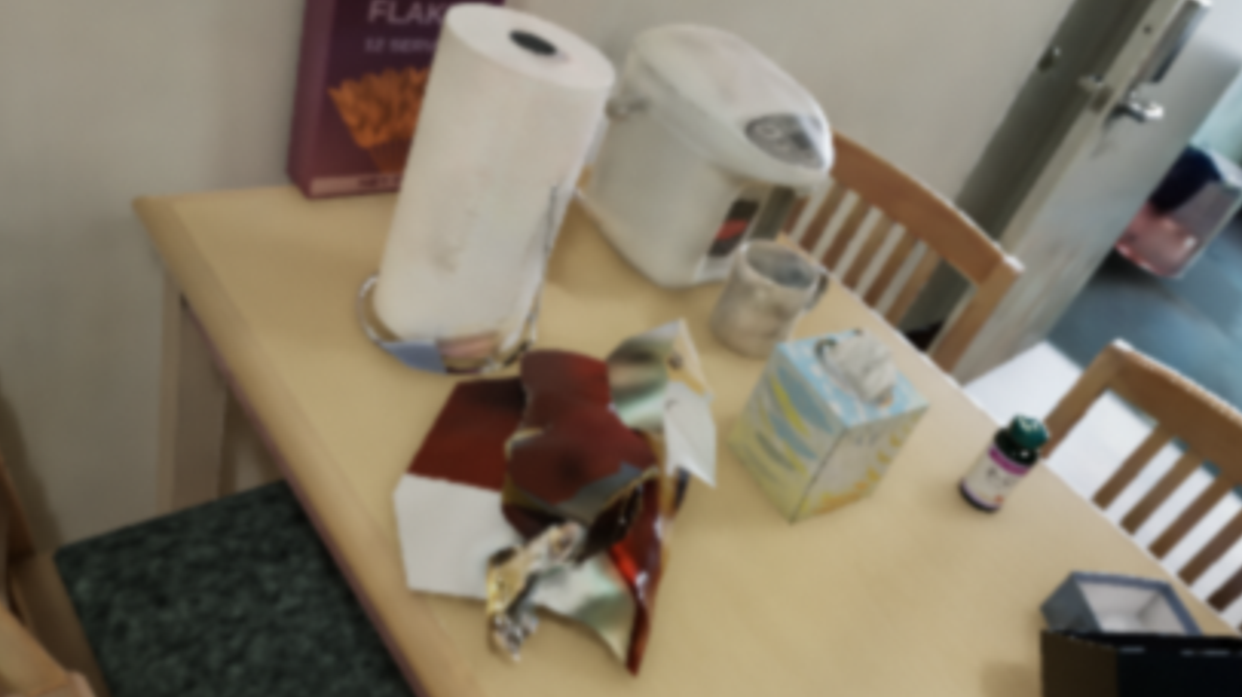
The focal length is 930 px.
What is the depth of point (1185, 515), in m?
1.189
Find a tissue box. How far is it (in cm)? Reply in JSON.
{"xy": [815, 457], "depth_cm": 82.2}
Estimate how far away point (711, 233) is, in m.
1.036
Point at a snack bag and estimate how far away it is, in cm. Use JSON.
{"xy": [579, 426], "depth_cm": 68.3}
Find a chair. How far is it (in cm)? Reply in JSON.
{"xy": [873, 184], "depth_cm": 139.4}
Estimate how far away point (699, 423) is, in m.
0.706
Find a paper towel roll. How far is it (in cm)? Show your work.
Location: (463, 172)
Endpoints: (461, 357), (548, 21)
Apparent span = sqrt((548 - 461)^2 + (357 - 21)^2) = 347 px
Physical span ≈ 30.8 cm
Distance = focal length * physical span / apparent span = 930 * 30.8 / 347 = 82.5 cm
